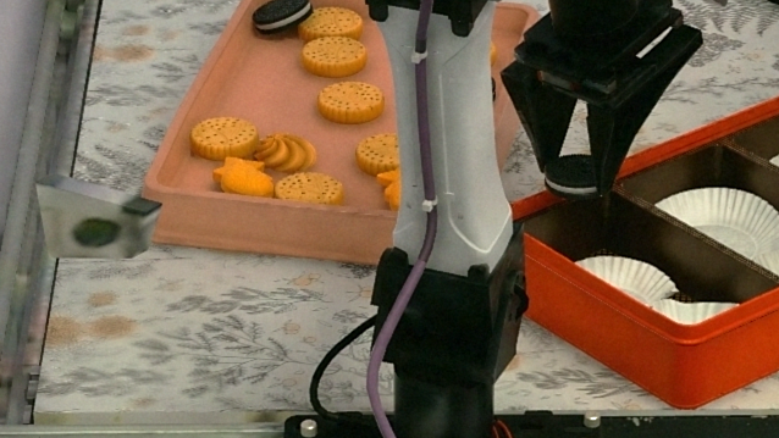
The real width of the swirl cookie seen at <277, 159> is roughly 0.04 meters.
The distance of the swirl cookie seen at <277, 159> from the round cookie seen at <364, 109> is about 0.10 meters.
